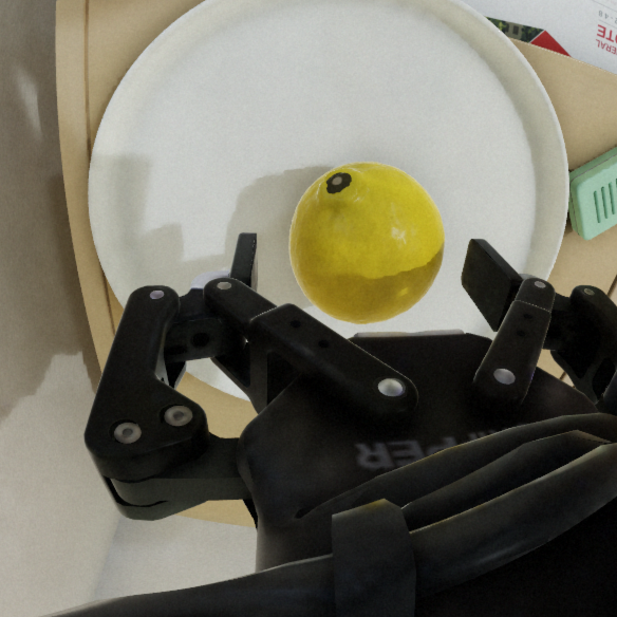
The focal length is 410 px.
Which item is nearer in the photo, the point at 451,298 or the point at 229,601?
the point at 229,601

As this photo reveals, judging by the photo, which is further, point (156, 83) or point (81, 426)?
point (81, 426)

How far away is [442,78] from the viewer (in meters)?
0.16

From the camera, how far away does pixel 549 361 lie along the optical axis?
291mm

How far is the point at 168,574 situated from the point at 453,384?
674 millimetres

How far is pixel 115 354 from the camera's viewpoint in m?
0.08

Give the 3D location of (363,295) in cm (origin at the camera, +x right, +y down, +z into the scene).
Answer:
(2.2, -0.5, 16.1)

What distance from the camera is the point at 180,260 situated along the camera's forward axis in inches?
8.83

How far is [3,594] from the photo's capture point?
0.26 metres

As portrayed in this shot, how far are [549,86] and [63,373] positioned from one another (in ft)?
1.64

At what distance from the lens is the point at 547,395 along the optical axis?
0.08m

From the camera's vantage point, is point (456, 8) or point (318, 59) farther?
point (318, 59)

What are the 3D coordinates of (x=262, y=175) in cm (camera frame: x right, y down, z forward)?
(-2.3, -6.5, 19.4)

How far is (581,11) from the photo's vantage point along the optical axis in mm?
160

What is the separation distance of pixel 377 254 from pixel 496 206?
0.10 m

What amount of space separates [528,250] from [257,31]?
0.19 meters

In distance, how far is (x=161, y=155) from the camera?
0.19 m

